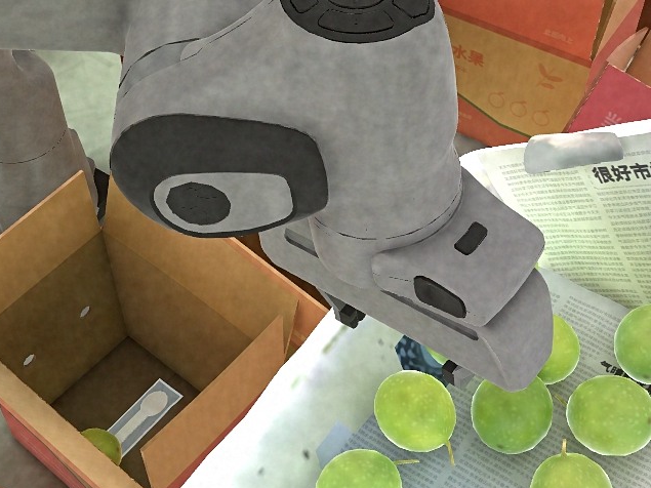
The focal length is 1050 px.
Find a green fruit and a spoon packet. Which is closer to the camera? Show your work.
Green fruit: at (416, 397), depth ≈ 70.5 cm
Spoon packet: at (148, 406), depth ≈ 115.1 cm
Depths: 70.5 < 115.1
Answer: green fruit
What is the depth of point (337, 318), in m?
0.72
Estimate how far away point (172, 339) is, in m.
1.13
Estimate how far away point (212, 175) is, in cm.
50.2
